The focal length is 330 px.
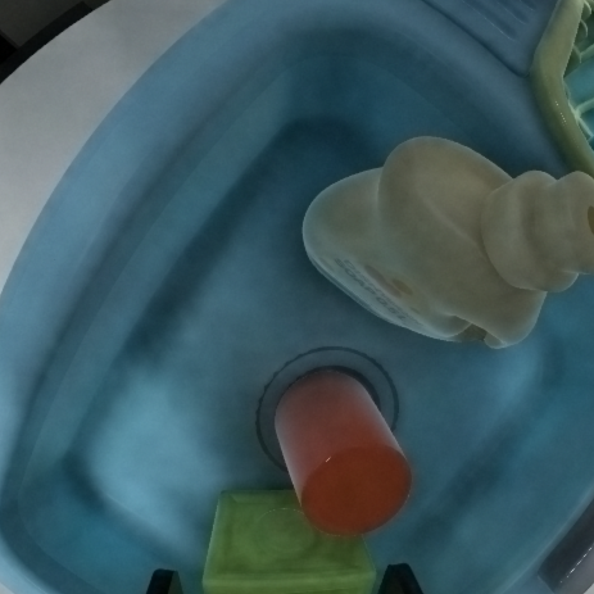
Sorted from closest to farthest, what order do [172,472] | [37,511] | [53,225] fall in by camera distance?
1. [53,225]
2. [37,511]
3. [172,472]

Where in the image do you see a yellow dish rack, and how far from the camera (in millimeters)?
(574, 144), 60 millimeters

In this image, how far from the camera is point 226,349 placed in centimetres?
11.9

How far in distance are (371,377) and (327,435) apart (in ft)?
0.17

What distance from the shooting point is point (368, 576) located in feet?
0.24

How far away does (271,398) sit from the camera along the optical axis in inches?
4.86

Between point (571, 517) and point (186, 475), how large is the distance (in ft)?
0.53

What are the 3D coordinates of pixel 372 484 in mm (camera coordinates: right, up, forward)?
(21, -47, 74)

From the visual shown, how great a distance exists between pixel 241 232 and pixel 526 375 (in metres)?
0.15

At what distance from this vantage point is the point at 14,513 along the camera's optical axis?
64 millimetres

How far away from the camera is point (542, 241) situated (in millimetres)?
36

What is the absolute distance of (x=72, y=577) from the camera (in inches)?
2.63

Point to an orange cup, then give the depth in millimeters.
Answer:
[359, 470], 73 millimeters

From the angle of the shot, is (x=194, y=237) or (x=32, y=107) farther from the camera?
(x=32, y=107)

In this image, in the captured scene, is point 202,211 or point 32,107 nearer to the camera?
point 202,211

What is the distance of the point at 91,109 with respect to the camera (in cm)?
14.5

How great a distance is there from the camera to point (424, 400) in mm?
129

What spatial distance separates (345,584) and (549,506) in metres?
0.09

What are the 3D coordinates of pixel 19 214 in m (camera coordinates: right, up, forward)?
(-0.158, 0.056, 0.142)

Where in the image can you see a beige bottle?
(458,239)

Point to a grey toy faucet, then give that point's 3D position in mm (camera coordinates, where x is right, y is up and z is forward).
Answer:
[562, 561], at (104, -89, 65)
